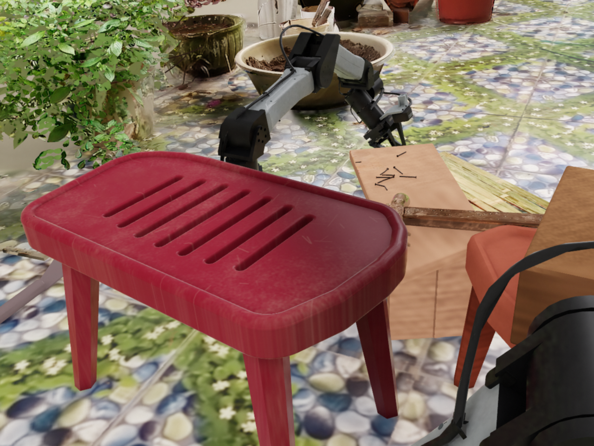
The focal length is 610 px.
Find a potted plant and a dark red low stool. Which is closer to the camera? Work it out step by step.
Potted plant: at (80, 98), depth ≈ 176.4 cm
Dark red low stool: at (336, 252), depth ≈ 70.2 cm
Compare the depths: 70.2 < 176.4
Answer: dark red low stool
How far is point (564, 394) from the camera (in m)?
0.254
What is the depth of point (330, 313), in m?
0.622
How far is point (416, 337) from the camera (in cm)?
103.0
